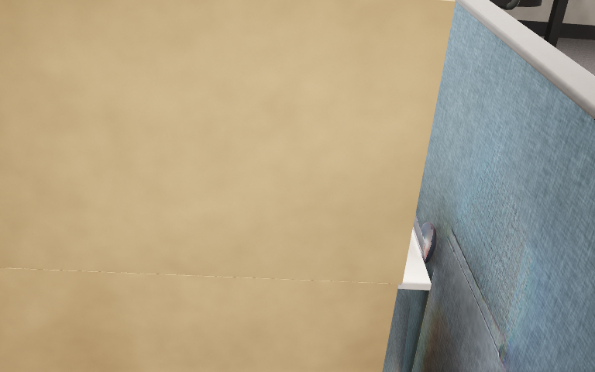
lens-to-spot at (58, 271) distance:
66.9 cm
the spot at (510, 353)–the spot at (89, 29) distance:
52.6 cm
distance from the spot at (402, 341) to the spot at (300, 144):
65.2 cm
the spot at (402, 341) or the spot at (478, 157) farther away:
the spot at (402, 341)
the spot at (89, 29) distance from lens:
55.4 cm
camera range to the spot at (510, 353):
68.1 cm
